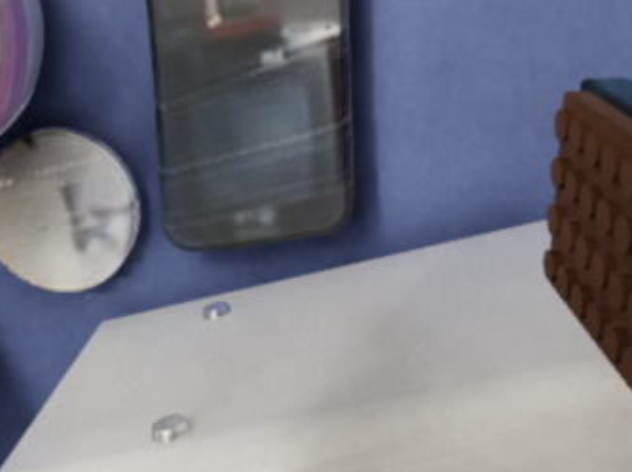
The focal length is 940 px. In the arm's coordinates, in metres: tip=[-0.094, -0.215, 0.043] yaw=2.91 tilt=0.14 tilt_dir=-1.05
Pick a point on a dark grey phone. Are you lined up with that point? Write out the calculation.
Dark grey phone: at (276, 152)
Where the gripper would land: (297, 63)
Gap right in the image ≈ -0.005 m
Gap up in the image ≈ -0.022 m
Image right, in the arm's axes = (cos(yaw), sin(yaw)) = (cos(2.91), sin(2.91)) = (-0.973, 0.230)
Image up, in the arm's axes = (-sin(yaw), cos(yaw)) = (-0.230, -0.973)
Move = gap right × image right + gap up × image up = -0.005 × (-0.973, 0.230) + (-0.022) × (-0.230, -0.973) = (0.010, 0.020) m
Target = tip + move = (-0.094, -0.215) + (0.010, 0.020) = (-0.084, -0.195) m
Length of the move = √(0.010² + 0.020²) = 0.022 m
Lined up (within 0.02 m)? 0.022 ≥ 0.02, so no
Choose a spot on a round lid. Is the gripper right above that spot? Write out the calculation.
Round lid: at (73, 239)
Where the gripper would land: (297, 63)
Gap right in the image ≈ -0.059 m
Gap up in the image ≈ -0.047 m
Image right, in the arm's axes = (cos(yaw), sin(yaw)) = (cos(2.91), sin(2.91)) = (-0.973, 0.230)
Image up, in the arm's axes = (-sin(yaw), cos(yaw)) = (-0.230, -0.973)
Move = gap right × image right + gap up × image up = -0.059 × (-0.973, 0.230) + (-0.047) × (-0.230, -0.973) = (0.068, 0.032) m
Target = tip + move = (-0.094, -0.215) + (0.068, 0.032) = (-0.026, -0.183) m
Length of the move = √(0.068² + 0.032²) = 0.075 m
Lined up (within 0.02 m)? 0.075 ≥ 0.02, so no
